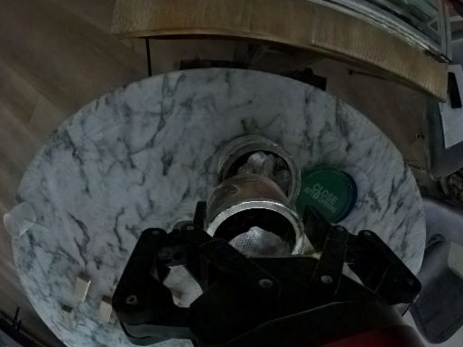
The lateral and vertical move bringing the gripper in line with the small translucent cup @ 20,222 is 35.0 centimeters to the left and 4.9 centimeters down.
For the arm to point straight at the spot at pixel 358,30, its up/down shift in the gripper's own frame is 21.8 centimeters up.
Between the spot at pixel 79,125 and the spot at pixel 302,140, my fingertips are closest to the spot at pixel 302,140.
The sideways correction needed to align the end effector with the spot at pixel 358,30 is 17.6 centimeters to the right.
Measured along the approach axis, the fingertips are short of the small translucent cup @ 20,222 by 6.5 centimeters.
